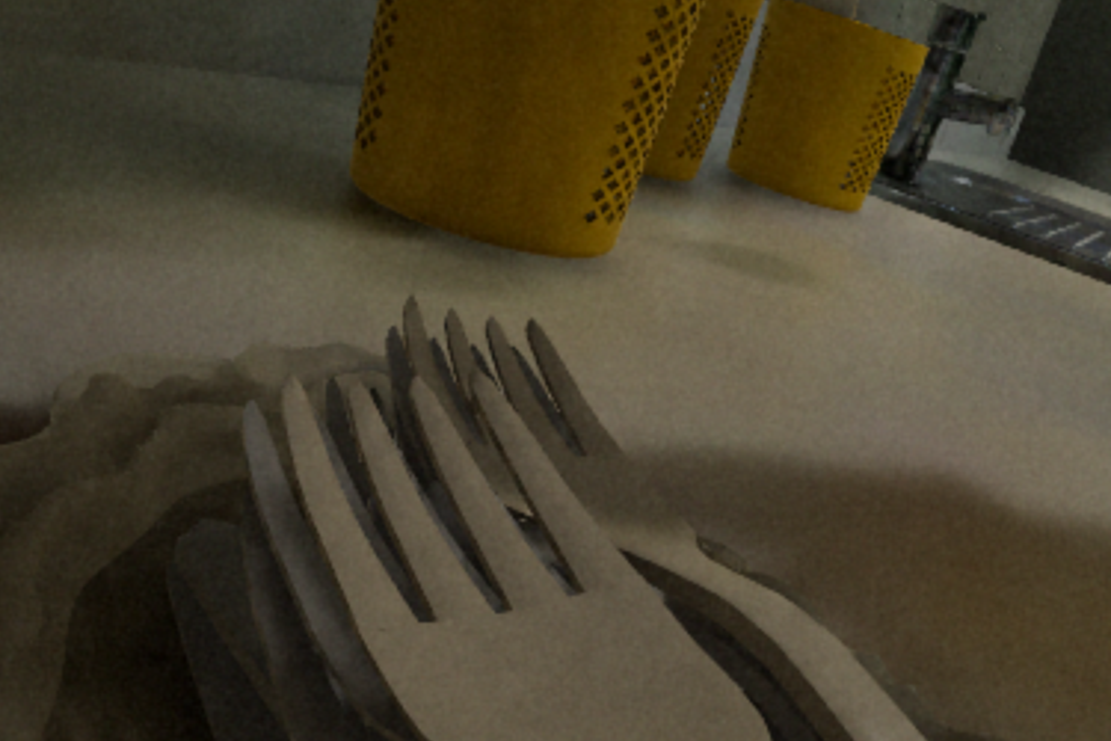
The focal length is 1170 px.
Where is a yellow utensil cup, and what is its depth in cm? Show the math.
Location: (546, 63)
Endpoints: (376, 7), (666, 109)
Apparent size = √((666 - 376)² + (109 - 7)²) = 307 px
Real size ≈ 8.7 cm
Depth = focal length · real size / apparent size = 1170 · 8.7 / 307 = 33.2 cm
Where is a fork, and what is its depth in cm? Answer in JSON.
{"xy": [653, 730], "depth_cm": 7.8}
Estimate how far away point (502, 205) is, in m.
0.332
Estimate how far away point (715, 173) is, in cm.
66.8
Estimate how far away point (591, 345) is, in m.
0.281
